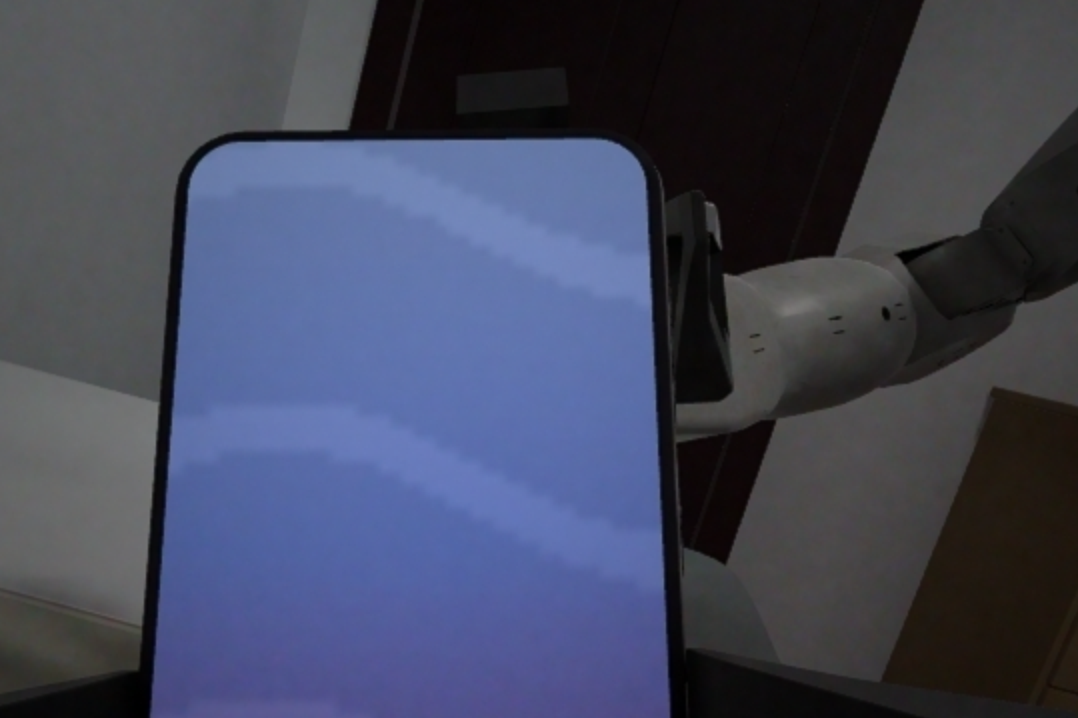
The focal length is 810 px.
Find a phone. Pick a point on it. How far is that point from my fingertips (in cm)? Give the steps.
Where the fingertips would meet: at (413, 707), depth ≈ 10.7 cm
Phone: at (515, 659), depth ≈ 10.1 cm
Forward = object depth - fingertip depth = 10.1 - 10.7 = -0.6 cm
Right of the fingertips ≈ 1.3 cm
Down from the fingertips ≈ -0.8 cm
Total distance = sqrt(forward^2 + right^2 + down^2) = sqrt((-0.6)^2 + 1.3^2 + (-0.8)^2) = 1.6 cm
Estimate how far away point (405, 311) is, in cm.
11.0
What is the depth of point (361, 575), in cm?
10.3
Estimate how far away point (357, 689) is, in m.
0.10
